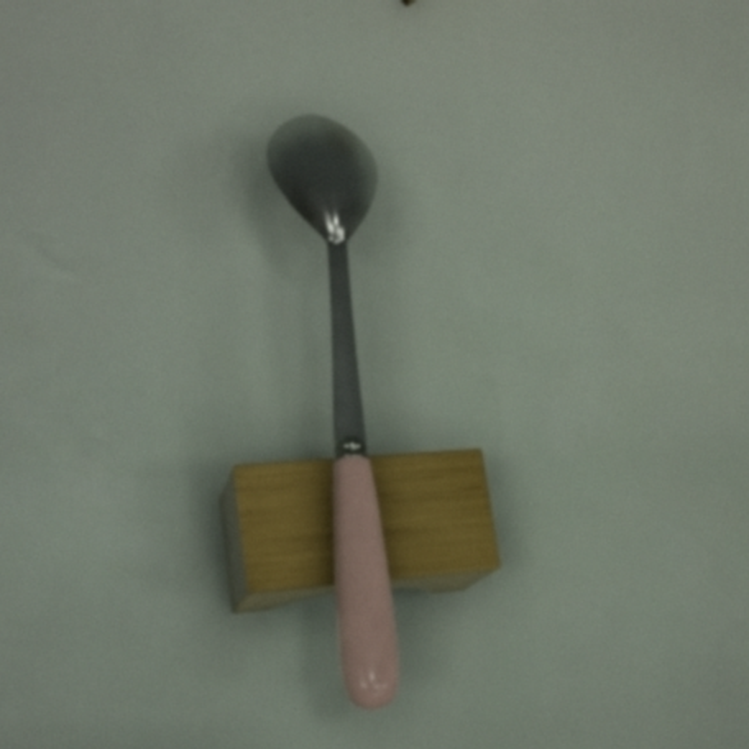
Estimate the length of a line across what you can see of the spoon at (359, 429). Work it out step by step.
Physical span ≈ 13.6 cm
Opposite edges: (314, 115), (397, 686)
Apparent span = sqrt((397 - 314)^2 + (686 - 115)^2) = 577 px
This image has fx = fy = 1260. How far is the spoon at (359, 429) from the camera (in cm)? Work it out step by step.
Depth = focal length * physical span / apparent span = 1260 * 13.6 / 577 = 29.7 cm
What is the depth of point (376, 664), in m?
0.262
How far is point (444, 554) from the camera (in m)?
0.284
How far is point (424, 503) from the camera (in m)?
0.286
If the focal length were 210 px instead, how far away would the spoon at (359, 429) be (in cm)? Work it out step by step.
Depth = focal length * physical span / apparent span = 210 * 13.6 / 577 = 4.9 cm
